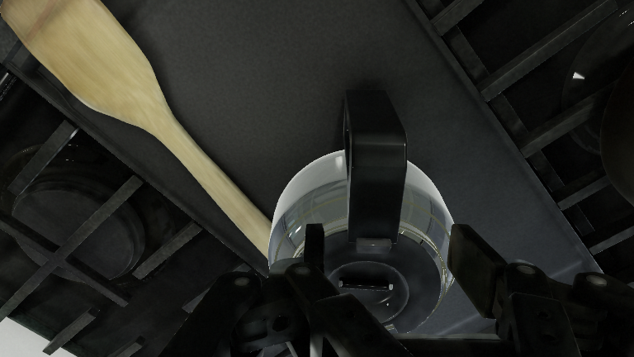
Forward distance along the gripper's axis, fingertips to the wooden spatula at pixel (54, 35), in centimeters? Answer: Around 10.6 cm.
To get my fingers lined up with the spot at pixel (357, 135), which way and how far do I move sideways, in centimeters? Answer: 0.9 cm to the left.
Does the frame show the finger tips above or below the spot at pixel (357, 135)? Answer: Below.
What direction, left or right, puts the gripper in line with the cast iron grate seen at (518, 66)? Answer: Right.
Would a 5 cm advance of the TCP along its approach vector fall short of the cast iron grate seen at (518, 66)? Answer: Yep.
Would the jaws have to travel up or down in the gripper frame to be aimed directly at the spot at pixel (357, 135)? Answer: Up.
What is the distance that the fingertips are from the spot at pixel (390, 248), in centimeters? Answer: Around 3.0 cm.
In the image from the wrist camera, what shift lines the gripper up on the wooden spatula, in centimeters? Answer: 19.5 cm to the left / 9.4 cm up.
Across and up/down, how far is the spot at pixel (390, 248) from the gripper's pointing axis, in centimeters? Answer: 0.9 cm to the right / 1.7 cm down.
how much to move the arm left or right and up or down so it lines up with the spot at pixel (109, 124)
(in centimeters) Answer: 18.0 cm to the left / 3.4 cm up.
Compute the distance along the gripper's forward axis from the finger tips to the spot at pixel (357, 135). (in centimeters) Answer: Around 2.7 cm.
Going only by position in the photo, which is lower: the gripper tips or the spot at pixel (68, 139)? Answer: The gripper tips.
